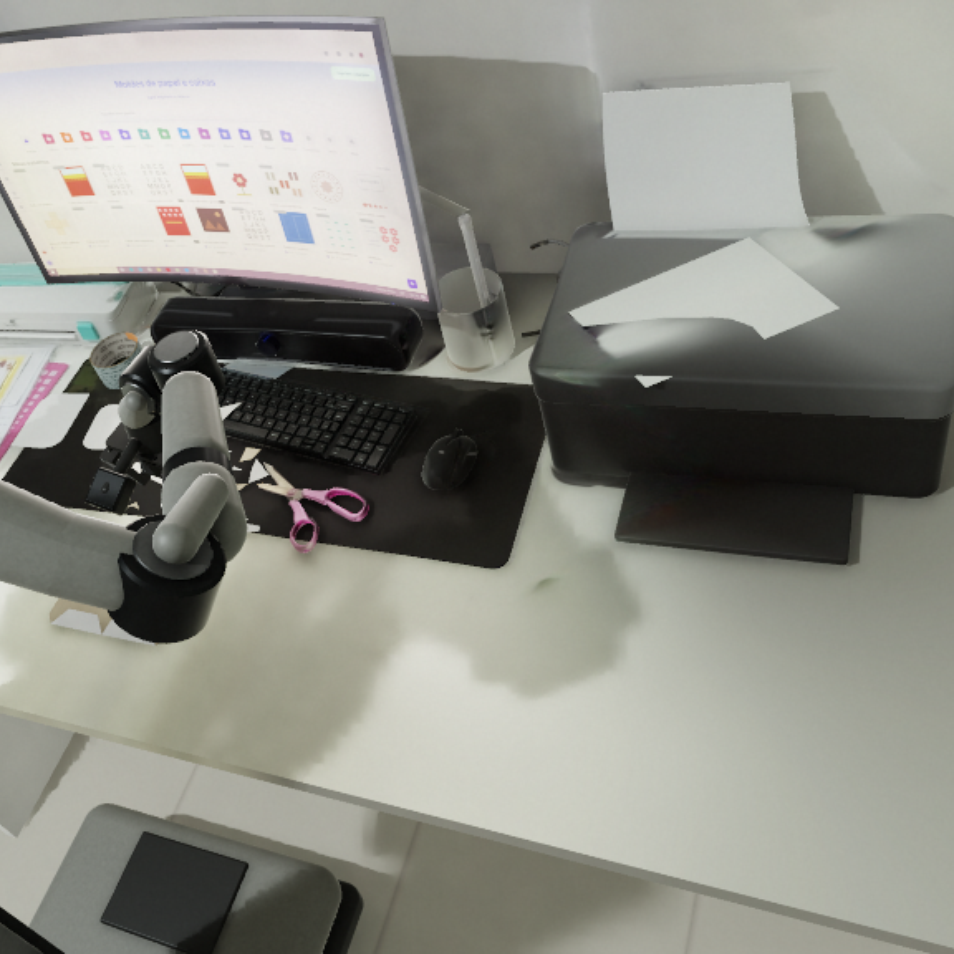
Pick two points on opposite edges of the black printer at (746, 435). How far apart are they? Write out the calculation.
True size: about 36.1 cm
Endpoints: (746, 228), (746, 554)
Size in pixels = 554 - 228 = 326 px
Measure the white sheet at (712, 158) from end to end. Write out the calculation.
True size: about 20.0 cm
Endpoints: (604, 164), (796, 154)
Size in pixels = sqrt((796 - 604)^2 + (164 - 154)^2) = 192 px
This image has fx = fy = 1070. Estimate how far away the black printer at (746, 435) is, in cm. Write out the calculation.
Distance from the camera = focal length * true size / size in pixels = 1070 * 36.1 / 326 = 118.5 cm
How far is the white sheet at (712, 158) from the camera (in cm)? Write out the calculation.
Distance from the camera = focal length * true size / size in pixels = 1070 * 20.0 / 192 = 111.5 cm
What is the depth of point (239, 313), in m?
1.51
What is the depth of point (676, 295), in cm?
113.5
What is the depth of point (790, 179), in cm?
114.5
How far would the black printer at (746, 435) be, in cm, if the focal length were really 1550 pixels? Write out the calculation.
Distance from the camera = focal length * true size / size in pixels = 1550 * 36.1 / 326 = 171.6 cm
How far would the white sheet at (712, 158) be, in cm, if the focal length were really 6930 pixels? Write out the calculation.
Distance from the camera = focal length * true size / size in pixels = 6930 * 20.0 / 192 = 721.9 cm
